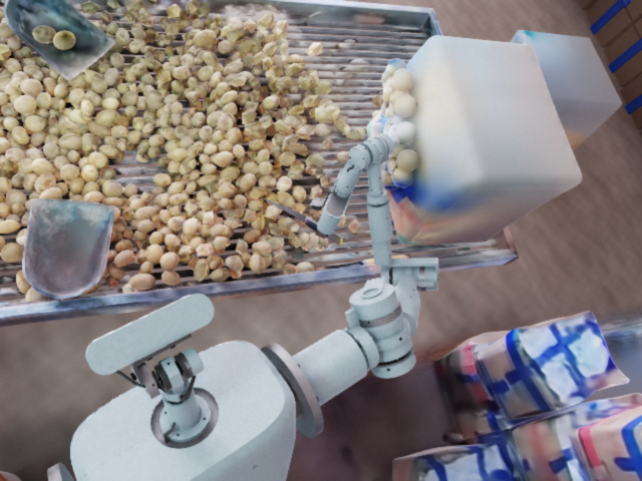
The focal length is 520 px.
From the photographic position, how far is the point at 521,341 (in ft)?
6.764

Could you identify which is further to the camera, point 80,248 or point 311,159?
point 311,159

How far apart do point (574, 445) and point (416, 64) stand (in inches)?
60.66

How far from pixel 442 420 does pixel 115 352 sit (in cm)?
205.5

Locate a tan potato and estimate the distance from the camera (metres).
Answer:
(12, 254), 1.220 metres

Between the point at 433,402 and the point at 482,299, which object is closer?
the point at 433,402

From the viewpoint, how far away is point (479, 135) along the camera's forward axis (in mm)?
1262

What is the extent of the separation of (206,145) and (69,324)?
107.7 cm

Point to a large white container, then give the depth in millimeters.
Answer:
(483,143), 1255 millimeters

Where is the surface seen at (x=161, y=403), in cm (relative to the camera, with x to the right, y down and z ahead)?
(-22.6, 23.1, 73.5)

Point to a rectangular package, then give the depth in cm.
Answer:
(557, 362), 208.3 cm

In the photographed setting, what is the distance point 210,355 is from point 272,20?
1274 mm

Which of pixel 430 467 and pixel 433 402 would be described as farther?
pixel 433 402

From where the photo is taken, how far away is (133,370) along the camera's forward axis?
1.977 feet

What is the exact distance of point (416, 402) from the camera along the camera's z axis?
2360mm

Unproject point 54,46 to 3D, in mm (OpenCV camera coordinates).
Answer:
(-739, -539, 1441)

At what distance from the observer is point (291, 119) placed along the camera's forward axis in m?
1.588

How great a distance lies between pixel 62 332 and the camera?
79.78 inches

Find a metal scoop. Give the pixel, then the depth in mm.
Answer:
(82, 242), 1269 mm

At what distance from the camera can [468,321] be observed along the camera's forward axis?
8.544 ft

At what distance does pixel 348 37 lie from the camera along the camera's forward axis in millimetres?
1875

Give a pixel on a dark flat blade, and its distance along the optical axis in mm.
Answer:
(305, 219), 1382 mm
